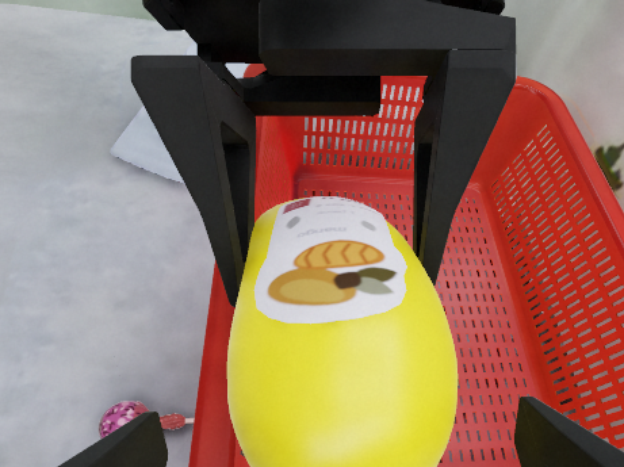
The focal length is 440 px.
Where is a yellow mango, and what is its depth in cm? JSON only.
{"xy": [376, 431], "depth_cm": 8.8}
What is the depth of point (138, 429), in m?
0.090
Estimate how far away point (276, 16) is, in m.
0.117
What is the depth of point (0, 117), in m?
0.409
